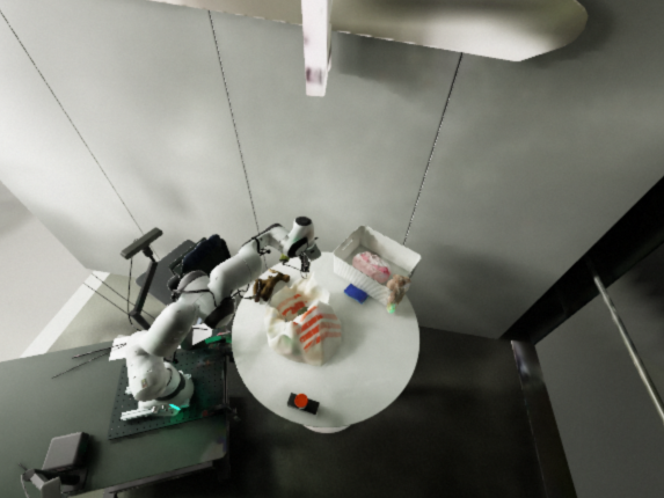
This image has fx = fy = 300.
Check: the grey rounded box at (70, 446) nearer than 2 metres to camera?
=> yes
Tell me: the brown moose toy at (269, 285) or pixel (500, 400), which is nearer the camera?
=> the brown moose toy at (269, 285)
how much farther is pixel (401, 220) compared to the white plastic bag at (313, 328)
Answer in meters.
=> 0.45 metres
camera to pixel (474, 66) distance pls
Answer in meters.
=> 1.18 metres
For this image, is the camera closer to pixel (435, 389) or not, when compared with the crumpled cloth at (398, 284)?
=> no
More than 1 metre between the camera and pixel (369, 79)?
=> yes
